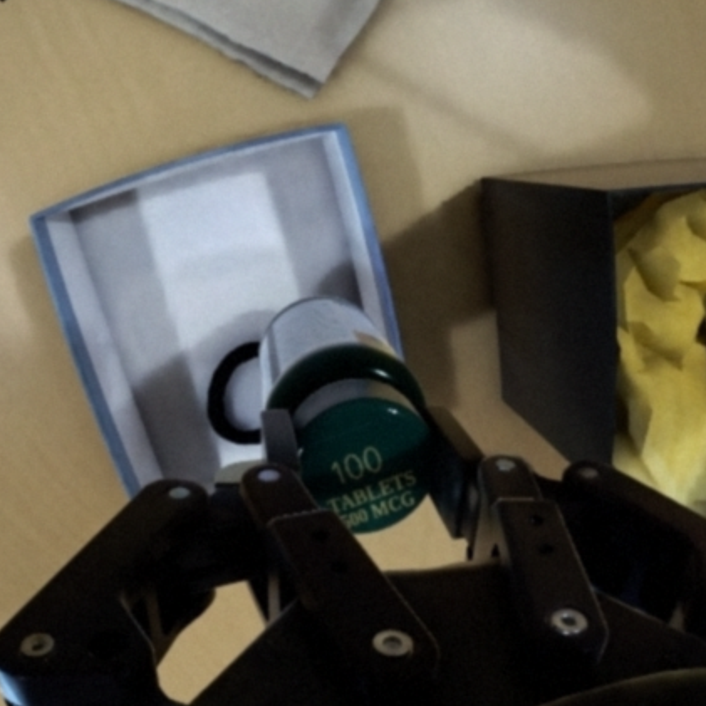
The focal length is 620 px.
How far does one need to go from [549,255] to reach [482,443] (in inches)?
5.16

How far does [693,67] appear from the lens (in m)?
0.297

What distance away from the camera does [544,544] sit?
95 millimetres

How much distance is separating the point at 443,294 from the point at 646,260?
11.3 centimetres

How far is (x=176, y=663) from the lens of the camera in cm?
34.6

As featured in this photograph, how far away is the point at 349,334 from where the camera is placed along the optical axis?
7.55 inches

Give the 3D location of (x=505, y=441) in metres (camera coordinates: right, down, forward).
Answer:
(0.087, 0.049, 0.340)

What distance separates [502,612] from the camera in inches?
3.45

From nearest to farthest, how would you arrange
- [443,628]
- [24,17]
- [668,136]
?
1. [443,628]
2. [24,17]
3. [668,136]

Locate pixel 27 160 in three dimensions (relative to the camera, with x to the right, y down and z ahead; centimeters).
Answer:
(-14.7, -9.2, 24.7)

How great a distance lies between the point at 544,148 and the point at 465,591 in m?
0.259

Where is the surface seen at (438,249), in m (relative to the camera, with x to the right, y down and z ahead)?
(0.042, -0.051, 0.299)

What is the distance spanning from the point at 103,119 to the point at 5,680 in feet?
0.812

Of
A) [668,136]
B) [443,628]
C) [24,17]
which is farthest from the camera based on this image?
[668,136]

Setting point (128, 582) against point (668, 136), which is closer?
point (128, 582)

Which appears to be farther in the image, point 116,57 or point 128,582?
point 116,57

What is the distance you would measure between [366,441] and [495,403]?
193mm

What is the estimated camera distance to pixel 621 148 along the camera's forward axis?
0.992 ft

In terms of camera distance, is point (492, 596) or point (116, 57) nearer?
point (492, 596)

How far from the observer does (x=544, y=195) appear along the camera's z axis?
23.3 cm

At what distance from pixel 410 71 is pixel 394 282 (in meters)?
0.103

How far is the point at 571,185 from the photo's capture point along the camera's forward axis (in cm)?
21.5

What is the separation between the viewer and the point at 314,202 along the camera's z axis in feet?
0.913
